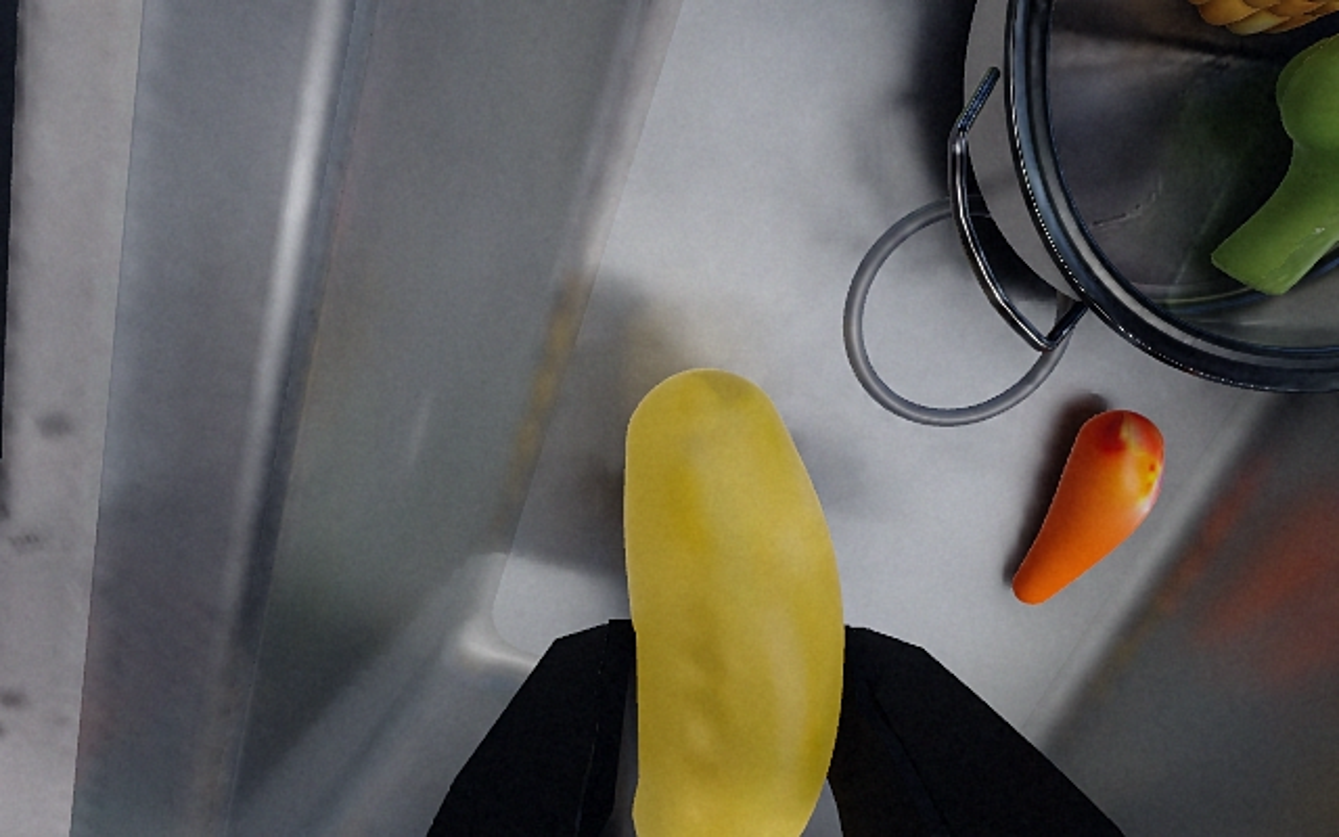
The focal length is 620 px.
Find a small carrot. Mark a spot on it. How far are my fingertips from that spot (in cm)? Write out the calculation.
Where the fingertips would meet: pixel (730, 683), depth ≈ 9.6 cm
Small carrot: pixel (1128, 471), depth ≈ 11.1 cm
Ahead = object depth - fingertip depth = 11.1 - 9.6 = 1.5 cm
Right of the fingertips ≈ 7.3 cm
Down from the fingertips ≈ -3.2 cm
Total distance = sqrt(ahead^2 + right^2 + down^2) = sqrt(1.5^2 + 7.3^2 + (-3.2)^2) = 8.1 cm
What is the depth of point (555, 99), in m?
0.09
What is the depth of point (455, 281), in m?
0.08
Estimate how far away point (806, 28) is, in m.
0.10
